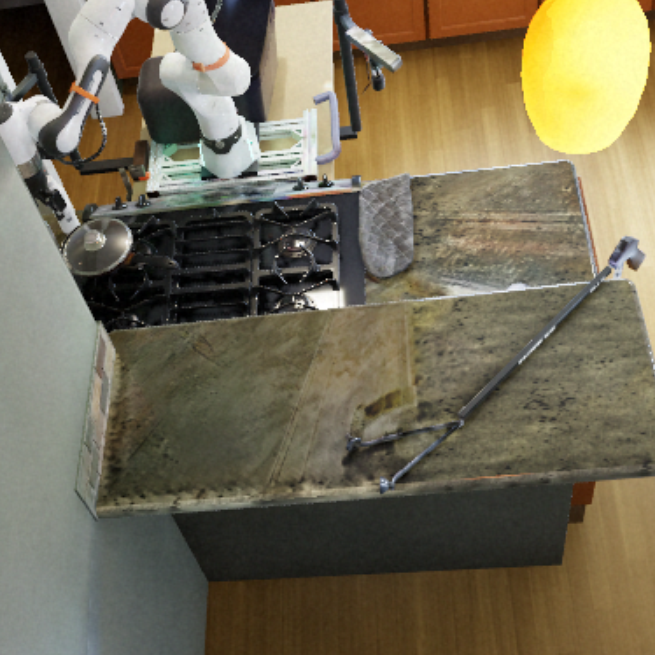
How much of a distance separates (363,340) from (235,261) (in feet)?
1.86

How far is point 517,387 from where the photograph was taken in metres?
2.26

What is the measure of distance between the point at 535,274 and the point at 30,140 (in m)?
1.28

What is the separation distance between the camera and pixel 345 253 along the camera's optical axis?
2.77 m

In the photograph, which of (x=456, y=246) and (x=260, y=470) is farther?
(x=456, y=246)

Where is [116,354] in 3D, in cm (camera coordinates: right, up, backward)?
(-49.8, -6.4, -244.5)

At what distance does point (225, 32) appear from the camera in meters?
3.16

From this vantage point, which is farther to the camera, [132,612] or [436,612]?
[436,612]

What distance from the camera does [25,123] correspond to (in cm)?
248.5

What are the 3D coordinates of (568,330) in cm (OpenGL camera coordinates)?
(52.5, -0.7, -233.1)

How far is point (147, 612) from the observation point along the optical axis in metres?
2.55

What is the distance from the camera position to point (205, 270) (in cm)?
275.7

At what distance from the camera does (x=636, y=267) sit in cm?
249.6

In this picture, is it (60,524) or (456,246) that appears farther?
(456,246)

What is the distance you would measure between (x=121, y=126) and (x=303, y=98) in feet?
4.98

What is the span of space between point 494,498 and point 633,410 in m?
0.69

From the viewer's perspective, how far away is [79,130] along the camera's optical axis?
97.69 inches
